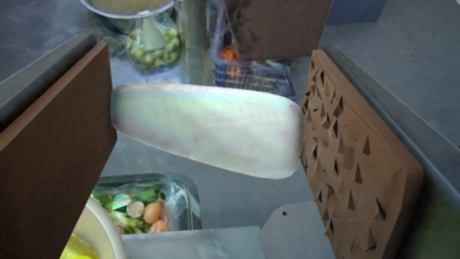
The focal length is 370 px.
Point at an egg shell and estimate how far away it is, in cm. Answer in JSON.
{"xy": [132, 211], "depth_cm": 85.1}
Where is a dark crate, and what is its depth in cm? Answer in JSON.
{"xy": [286, 66], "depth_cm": 164.4}
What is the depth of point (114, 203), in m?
0.846
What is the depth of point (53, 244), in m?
0.056
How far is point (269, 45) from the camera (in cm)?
168.0
